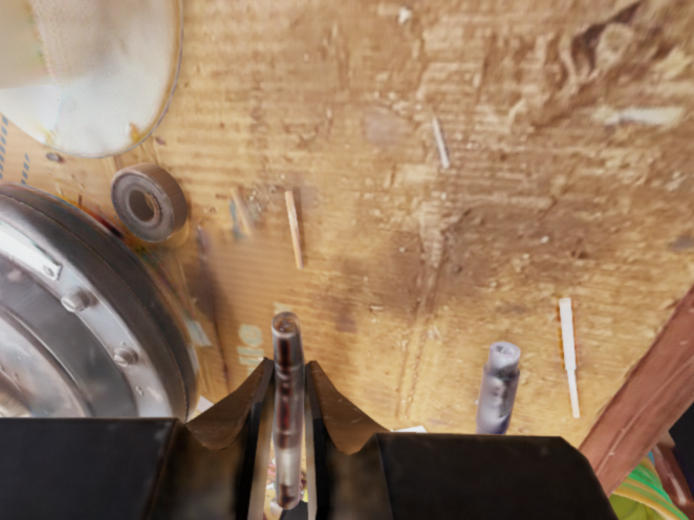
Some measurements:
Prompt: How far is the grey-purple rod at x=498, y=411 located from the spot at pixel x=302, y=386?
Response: 9.6 centimeters

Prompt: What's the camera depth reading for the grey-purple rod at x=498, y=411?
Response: 17.3 centimeters

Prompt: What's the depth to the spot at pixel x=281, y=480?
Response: 17.0 centimeters

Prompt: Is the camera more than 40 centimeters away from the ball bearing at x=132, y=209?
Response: no

